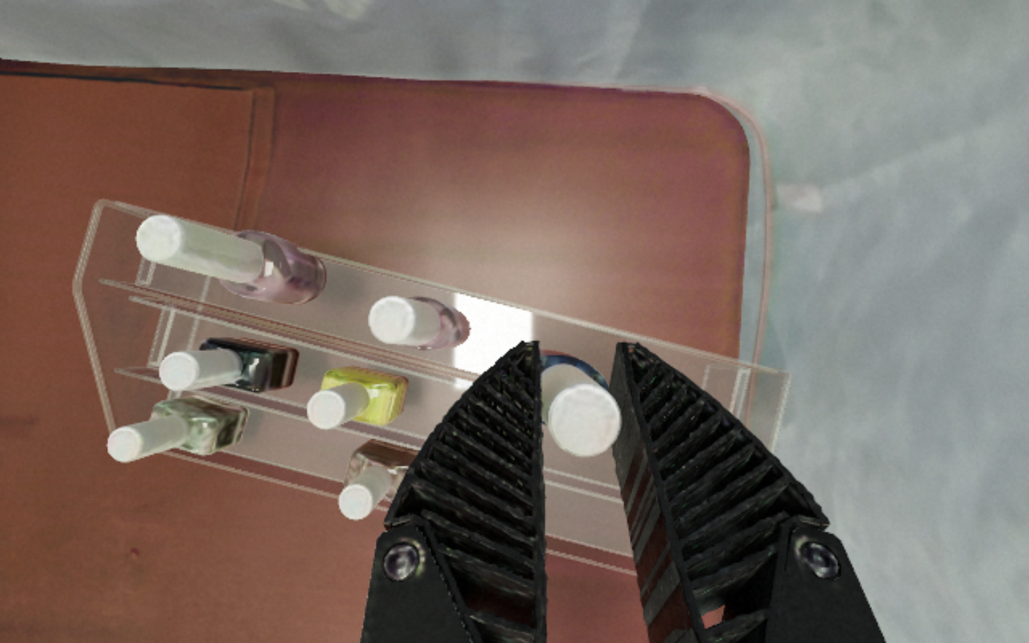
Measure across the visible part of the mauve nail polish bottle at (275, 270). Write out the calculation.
Physical size ≈ 2.8 cm
Edges: (265, 302), (285, 239)
Size in the image = √((285 − 265)² + (302 − 239)²) = 66 px
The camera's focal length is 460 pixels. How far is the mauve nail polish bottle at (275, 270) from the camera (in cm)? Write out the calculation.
Distance from the camera = focal length × physical size ÷ size in the image = 460 × 2.8 ÷ 66 = 19.5 cm
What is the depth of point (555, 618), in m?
0.28
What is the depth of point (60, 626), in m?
0.28
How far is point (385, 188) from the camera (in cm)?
28.8
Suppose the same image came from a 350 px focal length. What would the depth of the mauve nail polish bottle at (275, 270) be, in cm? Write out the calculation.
Distance from the camera = focal length × physical size ÷ size in the image = 350 × 2.8 ÷ 66 = 14.8 cm
